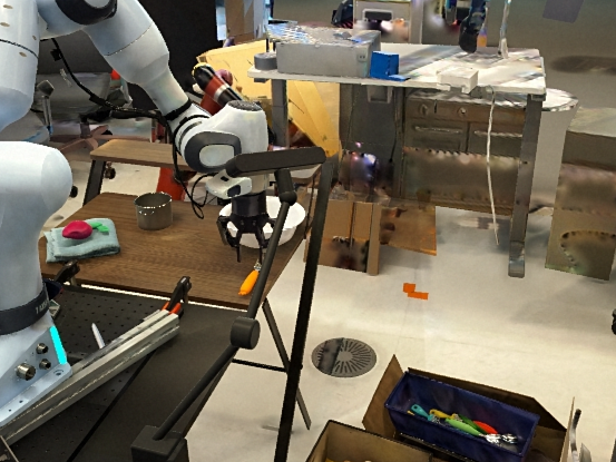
### Say the depth of the light blue folded towel @ (90,246).
It's about 172 cm away.

### Could you estimate how much farther pixel (453,459) is from the camera than pixel (218,316)?
53 cm farther.

### The stainless steel pot @ (156,203) and the light blue folded towel @ (90,246): distance?
~25 cm

